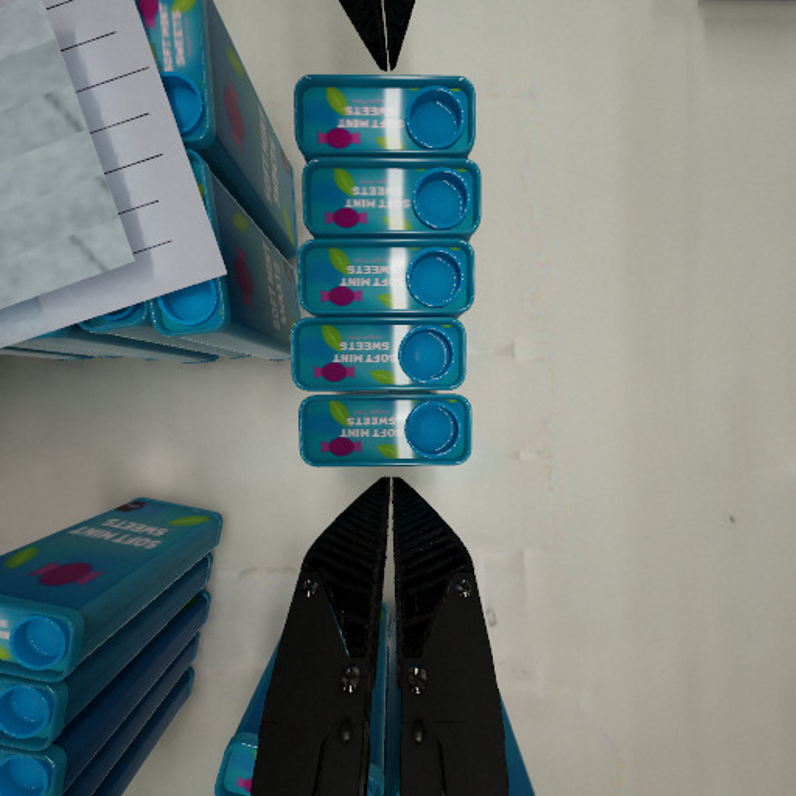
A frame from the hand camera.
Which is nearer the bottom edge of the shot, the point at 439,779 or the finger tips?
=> The point at 439,779 is nearer the bottom of the shot than the finger tips.
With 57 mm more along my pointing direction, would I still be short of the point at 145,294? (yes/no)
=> No.
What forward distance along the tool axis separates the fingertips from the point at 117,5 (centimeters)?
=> Roughly 9.2 cm ahead of the tips.
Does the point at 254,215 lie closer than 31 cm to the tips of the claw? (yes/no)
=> Yes.
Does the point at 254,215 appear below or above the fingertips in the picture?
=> In the picture, the point at 254,215 is above the fingertips.
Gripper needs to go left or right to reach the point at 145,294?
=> That's left.
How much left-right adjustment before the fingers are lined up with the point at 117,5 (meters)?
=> 0.121 m left, roughly.
